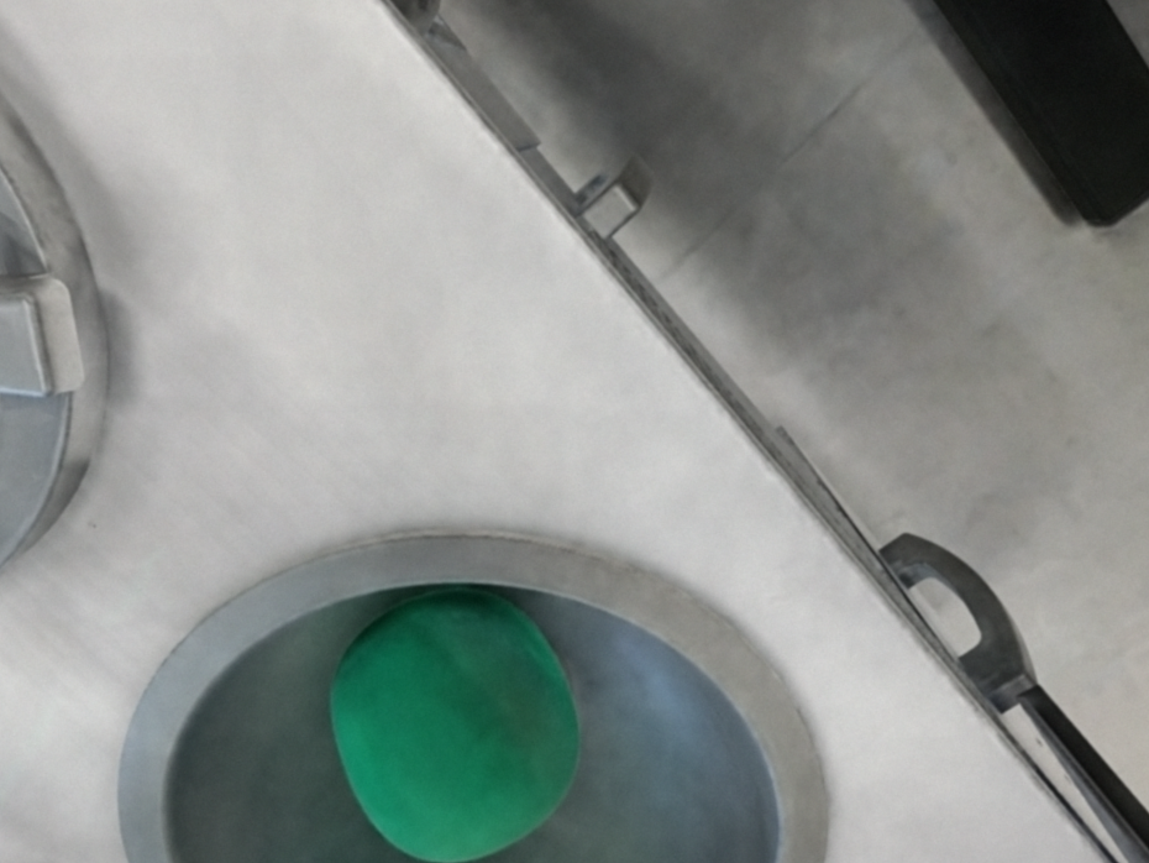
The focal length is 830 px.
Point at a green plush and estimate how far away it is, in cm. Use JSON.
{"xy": [473, 762], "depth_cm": 19.3}
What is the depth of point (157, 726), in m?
0.185
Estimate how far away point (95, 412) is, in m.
0.159
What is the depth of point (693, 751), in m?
0.232
